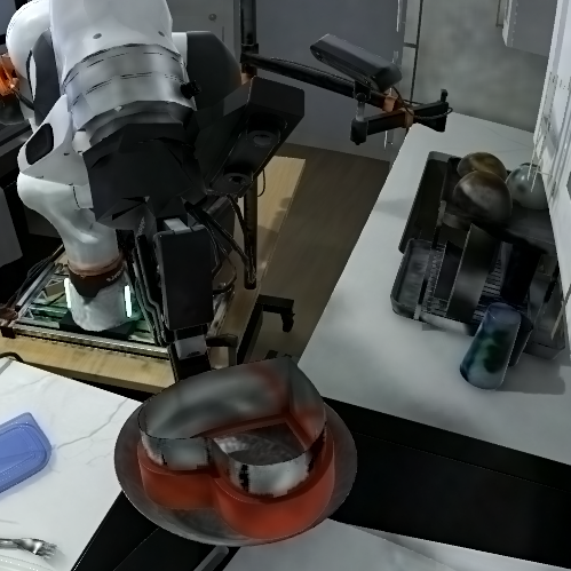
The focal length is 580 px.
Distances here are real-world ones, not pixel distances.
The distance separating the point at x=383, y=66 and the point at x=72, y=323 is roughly 34 in.
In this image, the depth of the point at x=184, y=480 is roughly 10 in.
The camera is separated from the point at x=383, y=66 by 29 in.
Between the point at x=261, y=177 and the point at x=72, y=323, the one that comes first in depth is the point at x=72, y=323.
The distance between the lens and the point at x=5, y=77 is 28 in.
